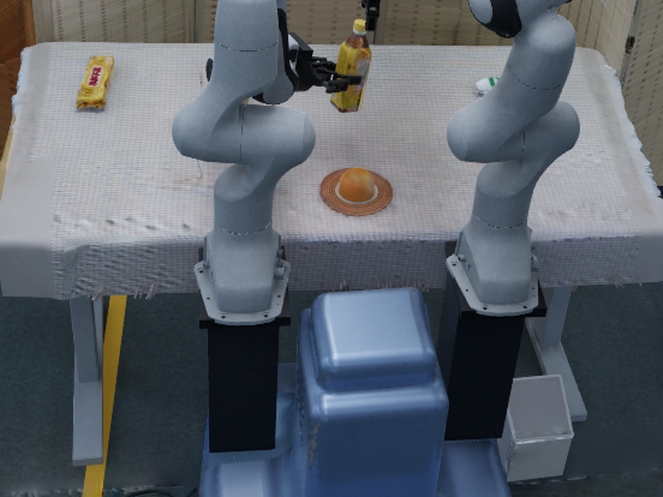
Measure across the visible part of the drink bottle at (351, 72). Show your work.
Real size ≈ 18.7 cm
Endpoints: (344, 112), (359, 31)
Size in pixels = √((359 - 344)² + (112 - 31)²) = 82 px
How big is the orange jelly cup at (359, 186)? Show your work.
Real size ≈ 8.4 cm
Endpoints: (336, 186), (375, 186)
Size in pixels = 375 - 336 = 39 px
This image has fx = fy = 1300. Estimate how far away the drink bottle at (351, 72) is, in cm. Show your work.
Distance = focal length · real size / size in pixels = 1300 · 18.7 / 82 = 296.5 cm
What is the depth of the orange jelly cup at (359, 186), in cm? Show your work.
Distance = focal length · real size / size in pixels = 1300 · 8.4 / 39 = 280.0 cm
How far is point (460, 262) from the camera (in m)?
2.61
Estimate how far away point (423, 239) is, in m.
2.71
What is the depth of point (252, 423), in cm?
273.5
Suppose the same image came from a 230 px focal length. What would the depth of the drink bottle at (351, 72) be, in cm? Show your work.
Distance = focal length · real size / size in pixels = 230 · 18.7 / 82 = 52.5 cm
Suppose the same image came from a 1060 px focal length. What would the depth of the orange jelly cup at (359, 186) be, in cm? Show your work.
Distance = focal length · real size / size in pixels = 1060 · 8.4 / 39 = 228.3 cm
